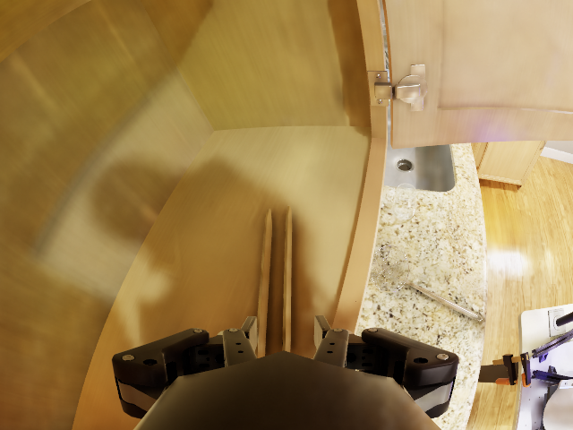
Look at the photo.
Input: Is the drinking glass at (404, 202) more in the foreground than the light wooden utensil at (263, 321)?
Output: No
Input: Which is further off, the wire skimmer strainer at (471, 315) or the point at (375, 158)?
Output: Measured from the camera, the farther of the wire skimmer strainer at (471, 315) and the point at (375, 158) is the wire skimmer strainer at (471, 315).
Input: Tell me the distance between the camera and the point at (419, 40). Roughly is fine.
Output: Measured from the camera, the point at (419, 40) is 0.17 meters away.
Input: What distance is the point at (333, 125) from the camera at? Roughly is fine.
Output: The z-distance from the camera to the point at (333, 125) is 0.33 meters.
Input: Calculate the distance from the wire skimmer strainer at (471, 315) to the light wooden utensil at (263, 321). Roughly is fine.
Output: The distance from the wire skimmer strainer at (471, 315) to the light wooden utensil at (263, 321) is 0.64 meters.
